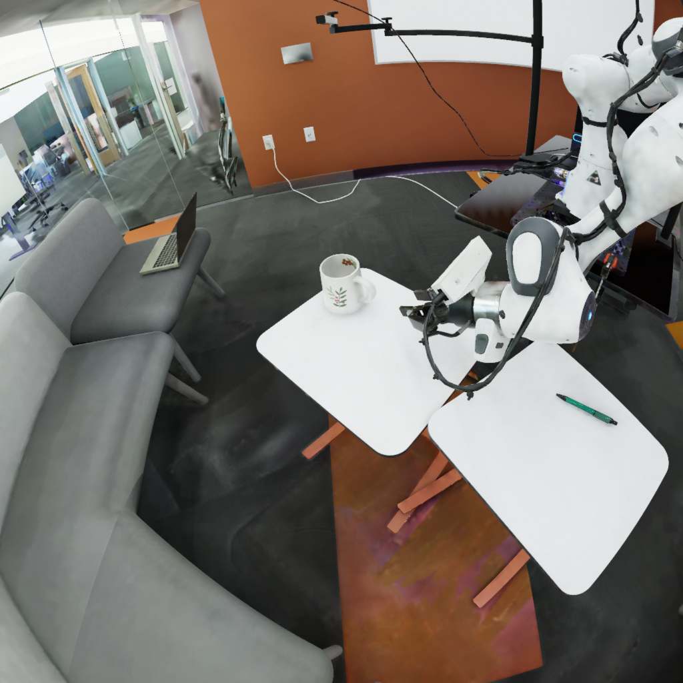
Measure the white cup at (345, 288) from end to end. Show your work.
True span ≈ 13.8 cm
Edges: (325, 258), (359, 310)
Span in pixels = √((359 − 325)² + (310 − 258)²) = 62 px
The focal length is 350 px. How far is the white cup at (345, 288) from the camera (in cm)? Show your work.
Depth = focal length × true span / span in pixels = 350 × 13.8 / 62 = 77.9 cm
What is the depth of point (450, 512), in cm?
104.6
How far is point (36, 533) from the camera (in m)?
0.66
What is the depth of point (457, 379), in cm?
65.7
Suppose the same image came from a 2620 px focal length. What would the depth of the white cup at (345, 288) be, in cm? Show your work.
Depth = focal length × true span / span in pixels = 2620 × 13.8 / 62 = 583.2 cm
